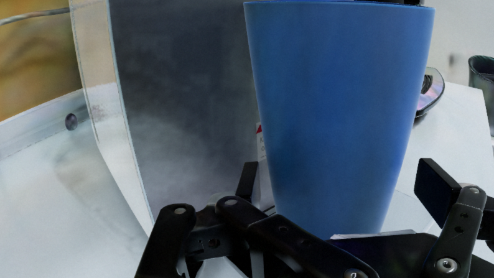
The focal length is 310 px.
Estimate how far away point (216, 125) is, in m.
0.175
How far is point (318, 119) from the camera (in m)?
0.115
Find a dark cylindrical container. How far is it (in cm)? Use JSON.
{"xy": [484, 65], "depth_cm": 70.9}
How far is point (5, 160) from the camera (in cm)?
34.1
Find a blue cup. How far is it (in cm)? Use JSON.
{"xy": [321, 81], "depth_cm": 10.7}
